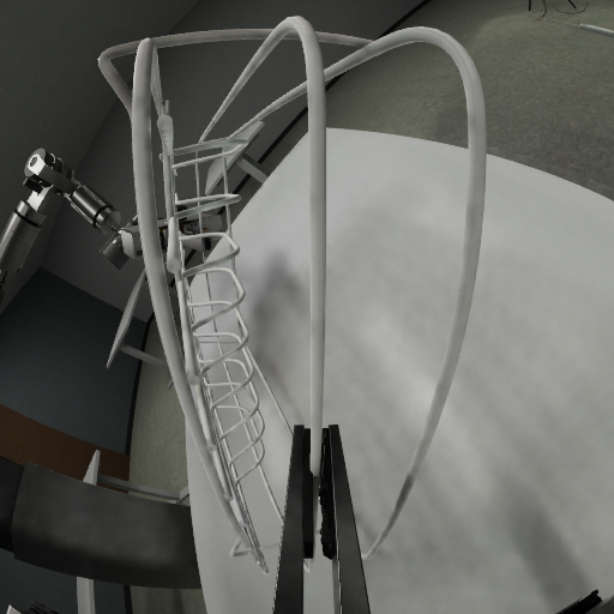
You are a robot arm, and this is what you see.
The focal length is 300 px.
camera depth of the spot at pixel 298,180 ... 0.714 meters
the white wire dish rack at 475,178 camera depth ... 0.059 meters
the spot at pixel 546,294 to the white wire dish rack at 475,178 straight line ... 0.206 meters
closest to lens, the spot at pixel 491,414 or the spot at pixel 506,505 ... the spot at pixel 506,505
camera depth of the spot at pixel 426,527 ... 0.182 meters
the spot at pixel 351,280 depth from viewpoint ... 0.390 meters
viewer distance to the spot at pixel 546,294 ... 0.194 meters
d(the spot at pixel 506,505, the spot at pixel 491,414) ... 0.072 meters
